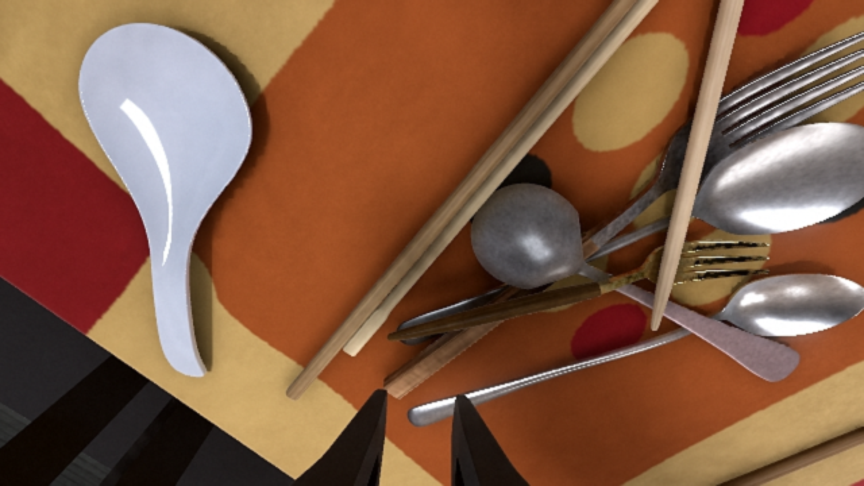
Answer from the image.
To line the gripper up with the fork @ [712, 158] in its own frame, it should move 11 centimetres right and 6 centimetres up.
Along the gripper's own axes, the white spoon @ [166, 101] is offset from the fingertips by 9 centimetres left, 8 centimetres up and 6 centimetres forward.
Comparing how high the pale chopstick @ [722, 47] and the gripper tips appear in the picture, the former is higher.
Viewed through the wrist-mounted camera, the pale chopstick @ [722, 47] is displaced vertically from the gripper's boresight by 9 centimetres up.
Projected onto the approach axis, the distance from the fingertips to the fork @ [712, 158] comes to 6 centimetres.
